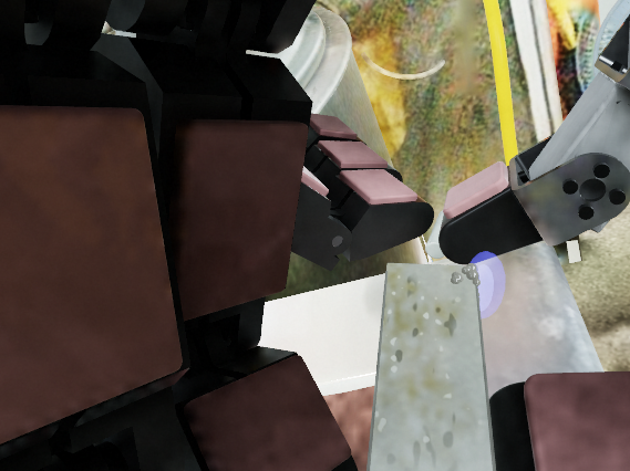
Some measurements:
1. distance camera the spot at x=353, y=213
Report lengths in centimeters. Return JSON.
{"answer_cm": 18.4}
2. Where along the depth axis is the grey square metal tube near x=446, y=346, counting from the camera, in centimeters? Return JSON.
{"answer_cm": 10.9}
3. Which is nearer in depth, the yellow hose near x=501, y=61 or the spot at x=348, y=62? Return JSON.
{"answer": "spot at x=348, y=62"}
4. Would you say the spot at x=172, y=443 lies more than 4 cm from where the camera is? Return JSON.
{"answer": true}
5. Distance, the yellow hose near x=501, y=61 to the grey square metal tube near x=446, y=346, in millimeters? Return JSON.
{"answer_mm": 676}
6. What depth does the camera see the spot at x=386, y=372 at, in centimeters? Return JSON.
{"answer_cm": 10.6}
